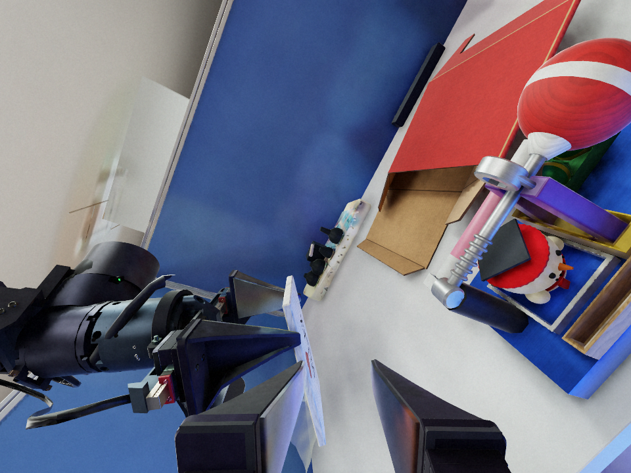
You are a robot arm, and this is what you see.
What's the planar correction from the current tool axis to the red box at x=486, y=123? right by 158 millimetres, up by 177 millimetres
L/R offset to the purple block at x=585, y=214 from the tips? right by 151 millimetres
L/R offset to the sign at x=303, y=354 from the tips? left by 27 millimetres
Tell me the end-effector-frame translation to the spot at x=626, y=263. right by 175 millimetres, up by 62 millimetres, forward by 6 millimetres
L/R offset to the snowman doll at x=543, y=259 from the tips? right by 137 millimetres
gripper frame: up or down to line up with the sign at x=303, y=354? down
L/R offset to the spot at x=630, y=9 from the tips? right by 287 millimetres
